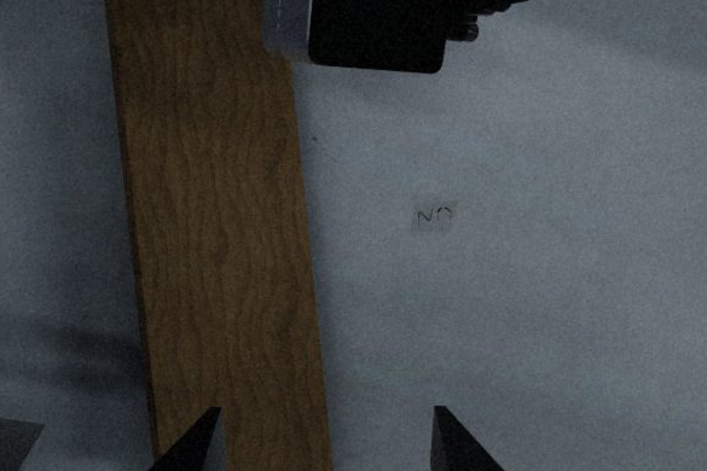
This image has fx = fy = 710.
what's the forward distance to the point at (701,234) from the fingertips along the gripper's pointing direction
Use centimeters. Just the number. 23.0
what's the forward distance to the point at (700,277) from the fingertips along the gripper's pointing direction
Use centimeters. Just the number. 22.0
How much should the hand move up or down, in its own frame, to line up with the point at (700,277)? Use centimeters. down 10.0
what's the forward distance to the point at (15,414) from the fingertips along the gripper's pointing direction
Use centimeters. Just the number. 13.9
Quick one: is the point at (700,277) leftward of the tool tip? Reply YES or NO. NO
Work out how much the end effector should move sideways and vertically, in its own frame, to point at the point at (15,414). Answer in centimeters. left 12.5; down 11.5
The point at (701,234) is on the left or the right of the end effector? right
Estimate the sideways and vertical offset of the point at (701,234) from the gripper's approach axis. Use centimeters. right 17.4; down 8.3
